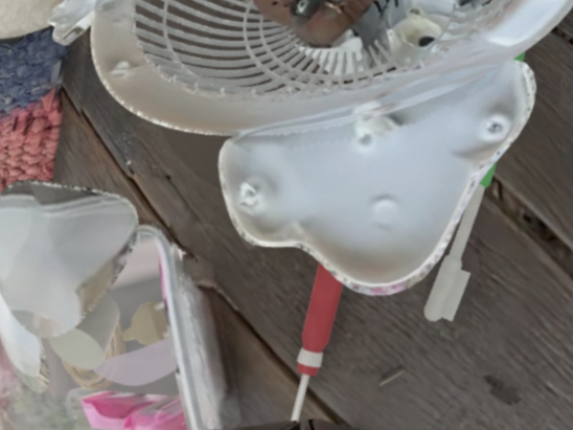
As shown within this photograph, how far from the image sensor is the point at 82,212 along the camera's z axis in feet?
0.489

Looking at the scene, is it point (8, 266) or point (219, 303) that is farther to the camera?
point (219, 303)

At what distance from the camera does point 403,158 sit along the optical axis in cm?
9.9

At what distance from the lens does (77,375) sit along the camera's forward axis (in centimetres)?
23.1

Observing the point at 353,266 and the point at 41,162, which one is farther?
the point at 41,162

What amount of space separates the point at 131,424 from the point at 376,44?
226 mm

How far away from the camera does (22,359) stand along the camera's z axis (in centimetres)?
17.7

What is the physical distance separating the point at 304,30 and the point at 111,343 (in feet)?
0.701

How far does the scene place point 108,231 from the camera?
157 millimetres

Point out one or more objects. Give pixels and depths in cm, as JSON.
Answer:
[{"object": "red handled screwdriver", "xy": [325, 286], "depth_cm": 18.7}]

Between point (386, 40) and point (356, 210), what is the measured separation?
125mm

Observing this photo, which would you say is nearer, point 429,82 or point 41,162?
point 429,82

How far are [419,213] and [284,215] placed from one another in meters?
0.036

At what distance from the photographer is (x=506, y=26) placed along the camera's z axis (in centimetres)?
9.8

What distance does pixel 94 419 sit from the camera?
0.187 meters

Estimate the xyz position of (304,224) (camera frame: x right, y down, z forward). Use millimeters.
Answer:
(5, 3, 105)

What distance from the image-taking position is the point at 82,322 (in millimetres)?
151

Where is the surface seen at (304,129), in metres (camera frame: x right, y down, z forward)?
(0.005, -0.023, 0.103)
